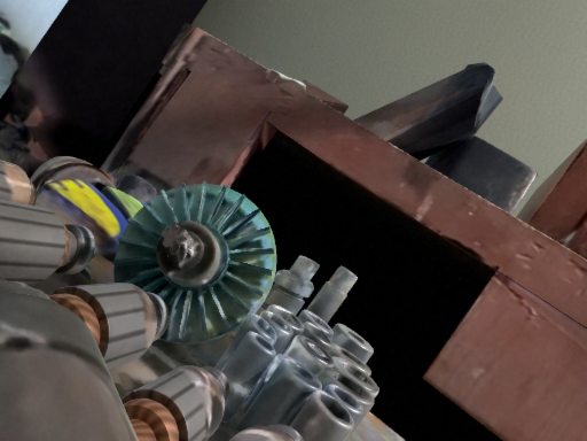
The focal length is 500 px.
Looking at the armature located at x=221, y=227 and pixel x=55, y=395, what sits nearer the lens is pixel x=55, y=395.
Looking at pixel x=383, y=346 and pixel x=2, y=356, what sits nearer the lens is pixel x=2, y=356.
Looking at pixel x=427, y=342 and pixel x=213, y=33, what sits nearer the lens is pixel x=427, y=342.
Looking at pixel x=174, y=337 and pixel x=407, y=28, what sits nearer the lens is pixel x=174, y=337.
